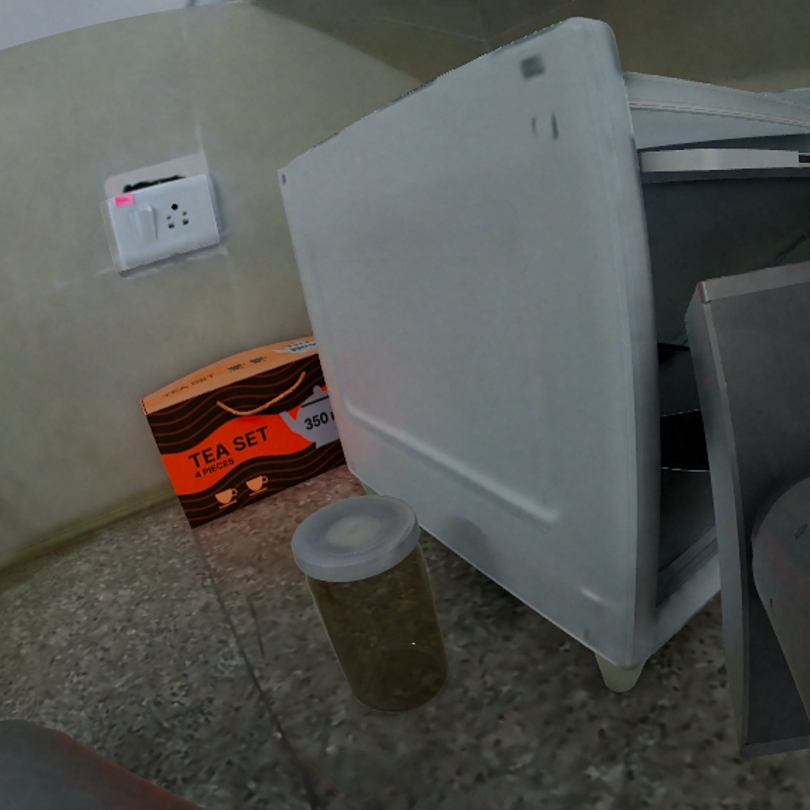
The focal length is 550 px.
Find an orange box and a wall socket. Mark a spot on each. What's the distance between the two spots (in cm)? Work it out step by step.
Orange box: at (184, 424), depth ≈ 54.0 cm
Wall socket: at (189, 208), depth ≈ 57.4 cm
Gap in the image plane ≈ 24.7 cm
Depth gap = 57.4 - 54.0 = 3.4 cm
Straight-line distance = √(gap in the image plane² + depth gap²) = √(24.7² + 3.4²) = 24.9 cm
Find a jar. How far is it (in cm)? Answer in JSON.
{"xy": [404, 666], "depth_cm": 28.3}
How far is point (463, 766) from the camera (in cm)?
25.7
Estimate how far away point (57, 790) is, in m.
0.06
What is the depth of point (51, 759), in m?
0.07
